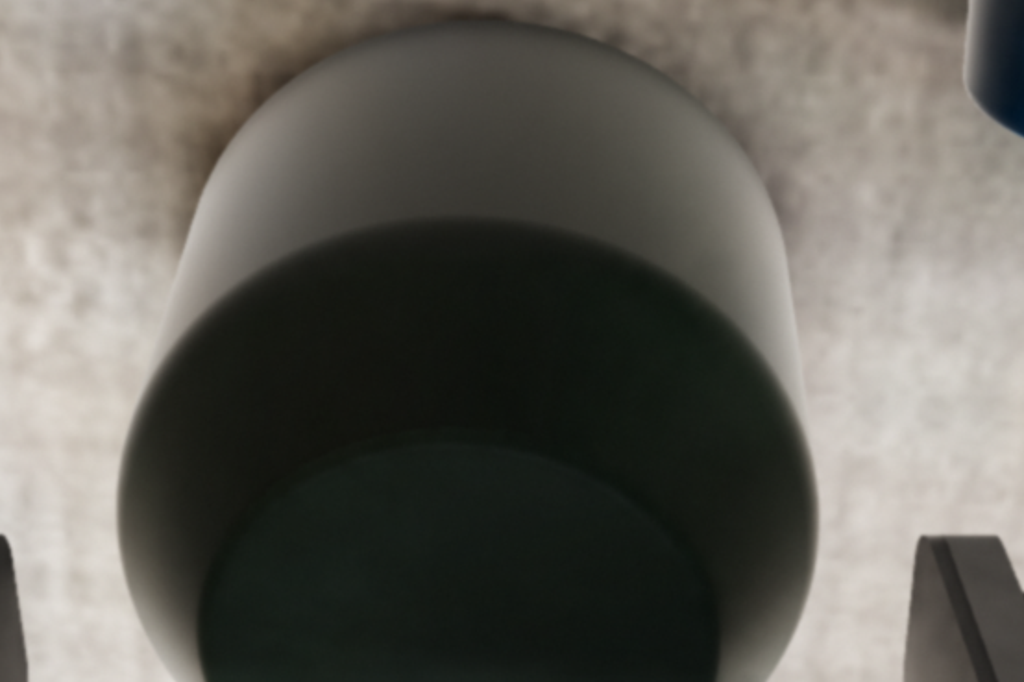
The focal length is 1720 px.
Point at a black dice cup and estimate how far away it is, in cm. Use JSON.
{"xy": [516, 461], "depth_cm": 14.9}
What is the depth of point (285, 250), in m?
0.163
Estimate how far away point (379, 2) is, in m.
0.202
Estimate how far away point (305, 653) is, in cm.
15.7
